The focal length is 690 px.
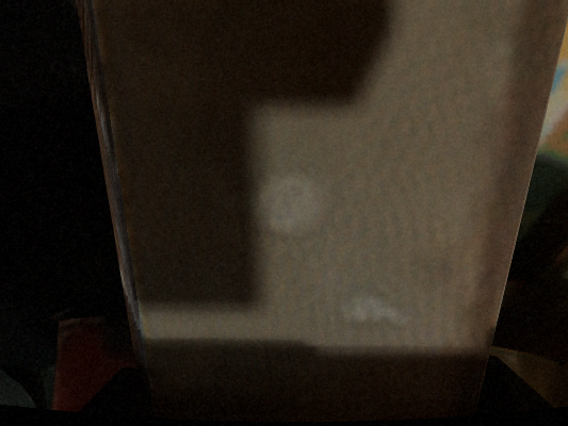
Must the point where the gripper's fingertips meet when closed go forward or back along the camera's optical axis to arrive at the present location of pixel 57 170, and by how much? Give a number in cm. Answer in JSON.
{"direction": "forward", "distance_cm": 10.7}

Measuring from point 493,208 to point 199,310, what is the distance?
0.048 m

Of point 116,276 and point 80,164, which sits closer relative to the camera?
point 80,164

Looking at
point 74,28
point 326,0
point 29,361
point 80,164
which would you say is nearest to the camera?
point 326,0

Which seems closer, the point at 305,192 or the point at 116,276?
the point at 305,192

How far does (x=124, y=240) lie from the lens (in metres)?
0.107

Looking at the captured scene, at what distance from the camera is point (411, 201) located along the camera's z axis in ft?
0.319

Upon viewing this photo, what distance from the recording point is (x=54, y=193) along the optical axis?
0.258 m

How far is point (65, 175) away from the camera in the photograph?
0.828 feet

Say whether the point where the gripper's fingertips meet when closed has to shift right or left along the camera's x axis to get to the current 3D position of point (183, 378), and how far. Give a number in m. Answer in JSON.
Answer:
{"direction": "left", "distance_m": 0.022}

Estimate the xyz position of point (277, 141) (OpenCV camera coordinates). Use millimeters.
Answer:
(-1, -10, 92)

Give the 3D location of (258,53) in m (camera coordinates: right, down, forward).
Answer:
(-0.003, -0.020, 0.086)

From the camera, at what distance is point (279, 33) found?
0.084m

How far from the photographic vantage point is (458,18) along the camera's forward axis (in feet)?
0.271

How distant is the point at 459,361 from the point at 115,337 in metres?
0.238

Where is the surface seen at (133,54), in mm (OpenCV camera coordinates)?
(-19, -20, 86)

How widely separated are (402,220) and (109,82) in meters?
0.045

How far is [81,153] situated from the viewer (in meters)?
0.247

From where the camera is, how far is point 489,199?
3.81 inches

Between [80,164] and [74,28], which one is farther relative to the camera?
[80,164]

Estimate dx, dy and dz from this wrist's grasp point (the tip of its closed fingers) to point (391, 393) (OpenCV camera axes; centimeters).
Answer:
(1.4, -0.4, -2.3)

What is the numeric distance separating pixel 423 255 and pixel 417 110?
24mm

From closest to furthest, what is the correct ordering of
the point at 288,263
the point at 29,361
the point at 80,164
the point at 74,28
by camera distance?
the point at 288,263 < the point at 74,28 < the point at 80,164 < the point at 29,361

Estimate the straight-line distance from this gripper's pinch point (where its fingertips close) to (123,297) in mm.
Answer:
218

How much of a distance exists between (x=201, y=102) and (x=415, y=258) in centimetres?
3.9

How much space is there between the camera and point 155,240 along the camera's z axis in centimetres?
10.2
